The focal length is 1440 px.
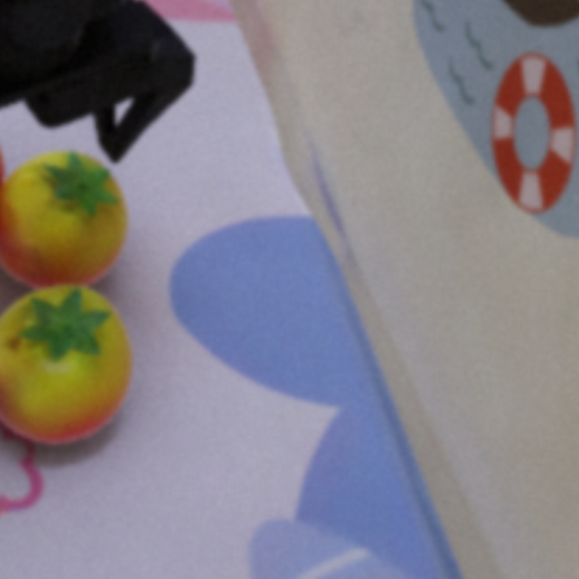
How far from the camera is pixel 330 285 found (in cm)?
80.0

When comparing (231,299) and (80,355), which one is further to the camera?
(231,299)

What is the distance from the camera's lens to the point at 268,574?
0.68m

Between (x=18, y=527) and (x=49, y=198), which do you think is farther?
(x=49, y=198)

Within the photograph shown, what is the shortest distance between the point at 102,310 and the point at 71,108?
0.450 feet

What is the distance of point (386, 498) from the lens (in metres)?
0.72

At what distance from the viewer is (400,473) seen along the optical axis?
730mm

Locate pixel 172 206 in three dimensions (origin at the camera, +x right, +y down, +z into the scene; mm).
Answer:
(-65, -47, 816)

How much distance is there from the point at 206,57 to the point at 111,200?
0.20 m

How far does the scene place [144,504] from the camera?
69.3cm

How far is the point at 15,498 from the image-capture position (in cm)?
68.3

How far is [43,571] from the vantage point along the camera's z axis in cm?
66.3

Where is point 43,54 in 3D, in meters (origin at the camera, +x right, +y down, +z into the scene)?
(-0.094, -0.090, 0.556)

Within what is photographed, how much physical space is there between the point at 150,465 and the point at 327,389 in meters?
0.10

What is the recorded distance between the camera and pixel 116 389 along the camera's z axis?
68.2 cm

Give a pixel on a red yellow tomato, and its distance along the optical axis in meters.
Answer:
[66, 338], 0.672 meters

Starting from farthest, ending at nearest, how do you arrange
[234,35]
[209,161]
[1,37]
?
[234,35]
[209,161]
[1,37]

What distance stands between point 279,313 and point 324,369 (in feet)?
0.14
